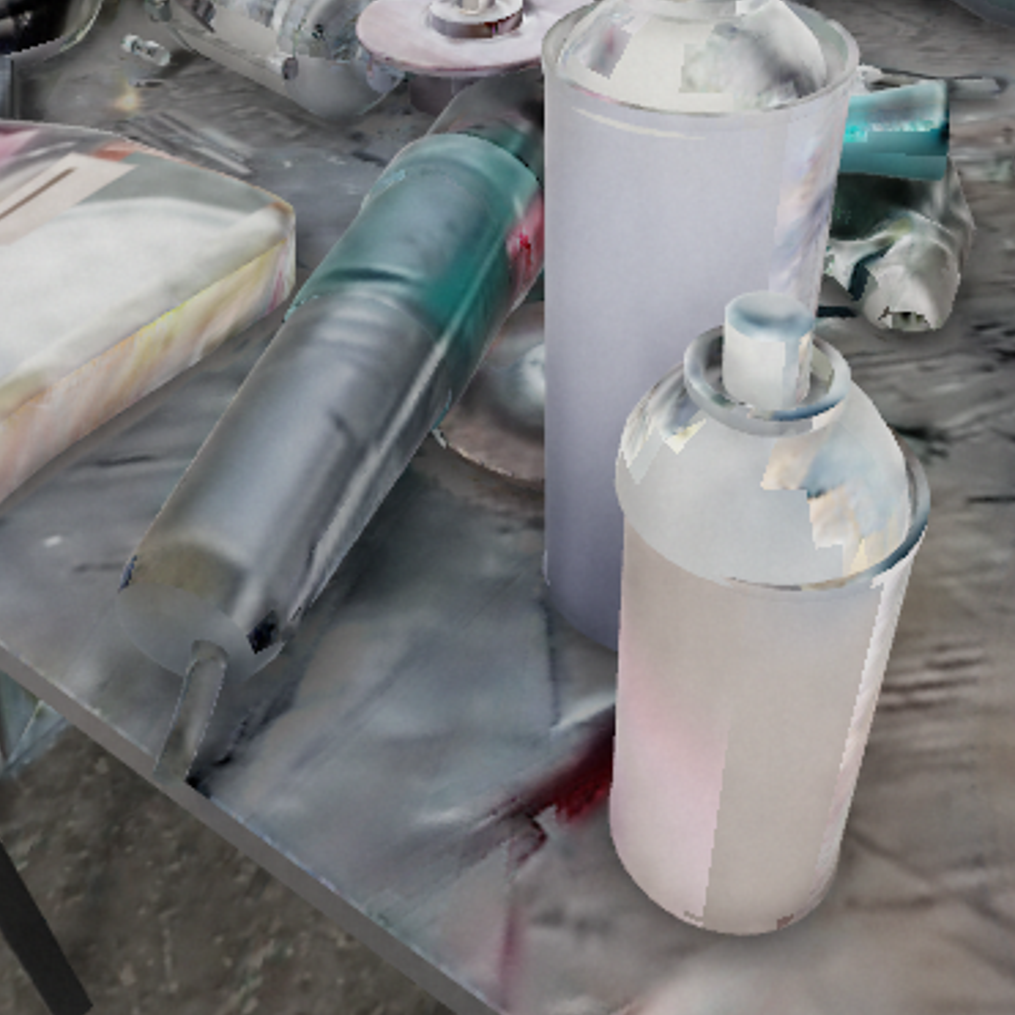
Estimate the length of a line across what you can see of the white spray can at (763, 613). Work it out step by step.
Real size ~ 5.1 cm
Edges: (621, 611), (896, 616)
Size in pixels = sqrt((896 - 621)**2 + (616 - 611)**2) = 275 px
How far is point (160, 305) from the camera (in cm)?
46.2
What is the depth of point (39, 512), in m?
0.43
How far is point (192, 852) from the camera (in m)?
1.21
